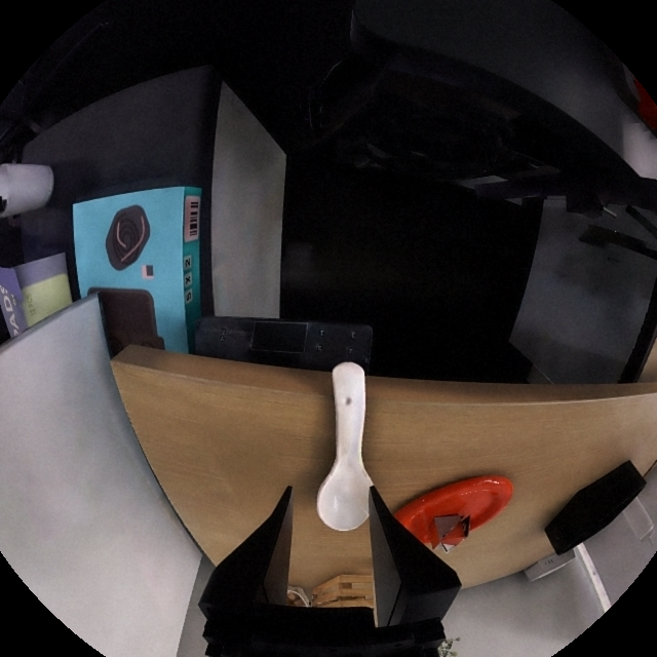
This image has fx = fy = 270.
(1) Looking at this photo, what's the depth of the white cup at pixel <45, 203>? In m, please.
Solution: 0.209 metres.
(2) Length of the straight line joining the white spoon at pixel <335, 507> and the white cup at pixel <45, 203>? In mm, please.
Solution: 521 millimetres.
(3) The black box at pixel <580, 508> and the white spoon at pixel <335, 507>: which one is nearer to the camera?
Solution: The white spoon.
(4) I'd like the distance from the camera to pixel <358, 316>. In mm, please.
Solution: 884 millimetres.
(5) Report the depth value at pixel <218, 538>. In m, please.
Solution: 0.260 metres.
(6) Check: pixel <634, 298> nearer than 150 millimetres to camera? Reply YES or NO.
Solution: NO.
